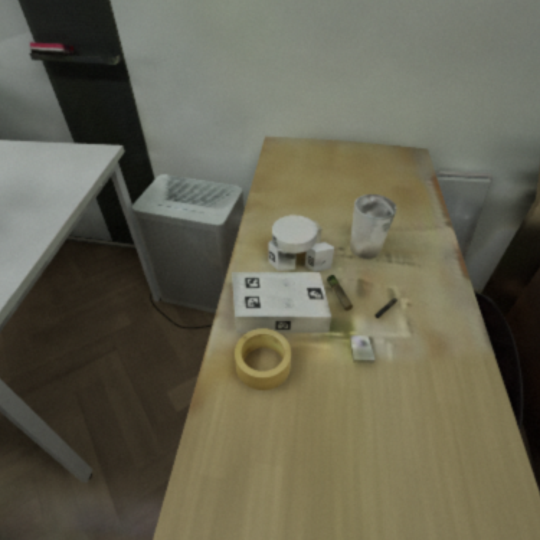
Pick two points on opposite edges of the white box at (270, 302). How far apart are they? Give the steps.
True span ≈ 18.5 cm
Edge pixels: (233, 302), (328, 302)
Span in pixels = 328 - 233 = 95 px
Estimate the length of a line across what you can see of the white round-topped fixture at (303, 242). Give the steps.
True span ≈ 13.1 cm
Edge pixels: (269, 241), (328, 244)
Span in pixels = sqrt((328 - 269)^2 + (244 - 241)^2) = 59 px
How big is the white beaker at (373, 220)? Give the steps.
True span ≈ 14.8 cm
Edge pixels: (369, 259), (376, 194)
Span in pixels = sqrt((376 - 369)^2 + (259 - 194)^2) = 65 px
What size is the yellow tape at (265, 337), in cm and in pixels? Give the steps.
True span ≈ 10.8 cm
Edge pixels: (262, 328), (262, 389)
Span in pixels = 389 - 328 = 61 px
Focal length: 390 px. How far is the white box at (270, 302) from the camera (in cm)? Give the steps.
Depth = focal length * true span / span in pixels = 390 * 18.5 / 95 = 75.9 cm
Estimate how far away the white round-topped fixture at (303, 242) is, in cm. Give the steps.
Depth = focal length * true span / span in pixels = 390 * 13.1 / 59 = 86.6 cm
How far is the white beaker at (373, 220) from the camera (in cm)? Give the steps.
Depth = focal length * true span / span in pixels = 390 * 14.8 / 65 = 88.8 cm
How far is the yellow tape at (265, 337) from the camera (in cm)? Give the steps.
Depth = focal length * true span / span in pixels = 390 * 10.8 / 61 = 69.0 cm
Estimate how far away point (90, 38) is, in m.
1.273
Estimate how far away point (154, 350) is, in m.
1.536
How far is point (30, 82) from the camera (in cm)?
142.9
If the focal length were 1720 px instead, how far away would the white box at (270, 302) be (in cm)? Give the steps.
Depth = focal length * true span / span in pixels = 1720 * 18.5 / 95 = 334.9 cm
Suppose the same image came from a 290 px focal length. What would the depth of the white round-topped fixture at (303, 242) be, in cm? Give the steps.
Depth = focal length * true span / span in pixels = 290 * 13.1 / 59 = 64.4 cm
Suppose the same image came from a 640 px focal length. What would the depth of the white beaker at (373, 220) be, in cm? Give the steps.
Depth = focal length * true span / span in pixels = 640 * 14.8 / 65 = 145.7 cm
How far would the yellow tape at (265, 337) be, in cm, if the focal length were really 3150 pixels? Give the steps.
Depth = focal length * true span / span in pixels = 3150 * 10.8 / 61 = 557.7 cm
